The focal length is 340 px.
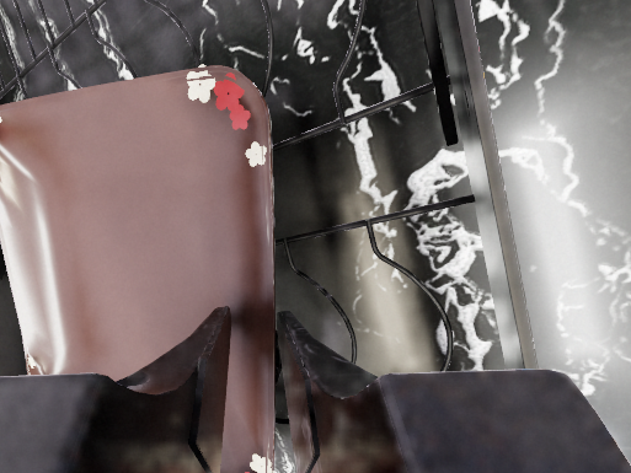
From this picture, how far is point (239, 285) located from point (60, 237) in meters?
0.127

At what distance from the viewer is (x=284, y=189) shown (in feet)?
0.529

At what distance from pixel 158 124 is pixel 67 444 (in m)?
0.134

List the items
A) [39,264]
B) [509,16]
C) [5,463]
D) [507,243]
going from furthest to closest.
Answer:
[39,264] > [509,16] > [507,243] > [5,463]

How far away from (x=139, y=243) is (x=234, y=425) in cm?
10.2

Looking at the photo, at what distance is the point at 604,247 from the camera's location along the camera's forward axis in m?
0.139

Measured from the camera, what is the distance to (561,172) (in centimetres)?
13.8

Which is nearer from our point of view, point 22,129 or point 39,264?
point 22,129

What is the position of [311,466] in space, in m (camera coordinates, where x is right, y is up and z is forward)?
(-0.002, -0.058, 0.082)

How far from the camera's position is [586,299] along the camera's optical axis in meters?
0.142

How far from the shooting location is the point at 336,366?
0.280 ft

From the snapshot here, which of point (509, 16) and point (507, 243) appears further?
point (509, 16)

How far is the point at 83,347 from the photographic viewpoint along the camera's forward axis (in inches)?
7.60

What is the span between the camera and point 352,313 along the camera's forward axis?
164 mm

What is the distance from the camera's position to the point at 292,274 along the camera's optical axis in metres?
0.168

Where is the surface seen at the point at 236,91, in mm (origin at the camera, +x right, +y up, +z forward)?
(-28, 47, 114)

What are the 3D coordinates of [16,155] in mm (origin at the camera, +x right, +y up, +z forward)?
(-170, 46, 170)

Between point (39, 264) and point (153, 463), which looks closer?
point (153, 463)

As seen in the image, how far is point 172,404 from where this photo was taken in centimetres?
5.7

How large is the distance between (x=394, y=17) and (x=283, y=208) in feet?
0.274

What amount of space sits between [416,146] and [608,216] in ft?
0.220

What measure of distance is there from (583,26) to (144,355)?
0.745 feet

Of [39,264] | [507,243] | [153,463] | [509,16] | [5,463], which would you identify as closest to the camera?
[5,463]
